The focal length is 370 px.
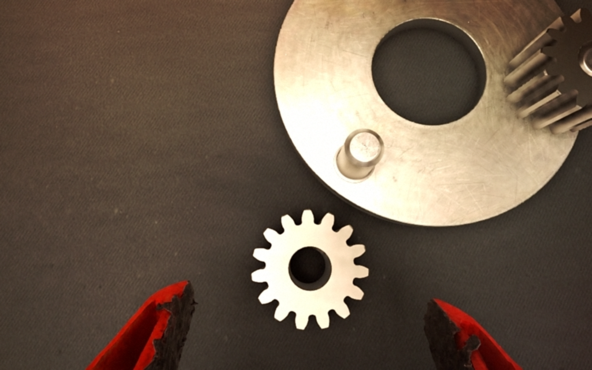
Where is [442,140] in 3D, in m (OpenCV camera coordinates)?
(0.063, -0.019, 0.158)

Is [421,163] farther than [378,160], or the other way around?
[421,163]

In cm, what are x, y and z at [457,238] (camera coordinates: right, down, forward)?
(6.9, 2.3, 15.9)

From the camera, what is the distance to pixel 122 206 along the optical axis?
16.2 centimetres

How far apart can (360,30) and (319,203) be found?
8.0 cm

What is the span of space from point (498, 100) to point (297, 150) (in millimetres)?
90

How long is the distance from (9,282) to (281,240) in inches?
4.69

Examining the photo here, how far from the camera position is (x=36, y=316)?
0.15 meters

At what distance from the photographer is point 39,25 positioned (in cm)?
17.6

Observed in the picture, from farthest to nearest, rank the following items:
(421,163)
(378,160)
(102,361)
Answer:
(421,163) > (378,160) > (102,361)

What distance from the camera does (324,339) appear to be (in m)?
0.15

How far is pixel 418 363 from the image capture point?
0.15 meters

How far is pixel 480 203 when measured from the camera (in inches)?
6.06

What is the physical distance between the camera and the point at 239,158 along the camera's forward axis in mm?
165

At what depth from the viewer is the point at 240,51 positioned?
6.85 inches

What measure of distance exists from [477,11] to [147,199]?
171 millimetres

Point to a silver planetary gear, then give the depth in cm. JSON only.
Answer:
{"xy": [337, 271], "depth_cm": 13.2}
